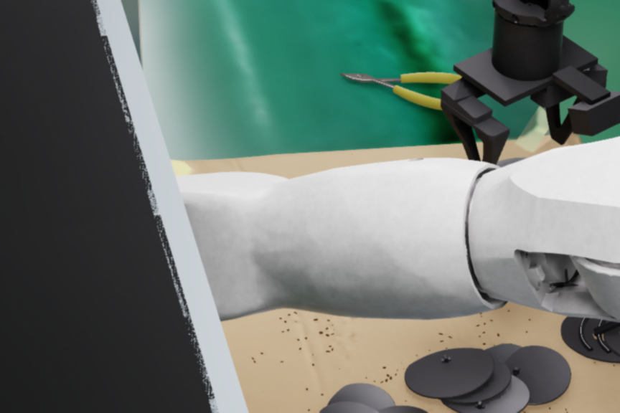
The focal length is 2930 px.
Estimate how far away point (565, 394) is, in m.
2.30
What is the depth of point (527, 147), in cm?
256.4
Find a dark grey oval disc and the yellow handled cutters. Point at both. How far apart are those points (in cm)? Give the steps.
Dark grey oval disc: pixel (444, 366), depth ~ 231.5 cm
Yellow handled cutters: pixel (407, 77), depth ~ 264.3 cm
Difference in the image plane ~ 24.3 cm
Depth difference = 264.3 - 231.5 = 32.8 cm
Total distance = sqrt(difference in the image plane**2 + depth difference**2) = sqrt(24.3**2 + 32.8**2) = 40.8 cm
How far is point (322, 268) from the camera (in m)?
1.91
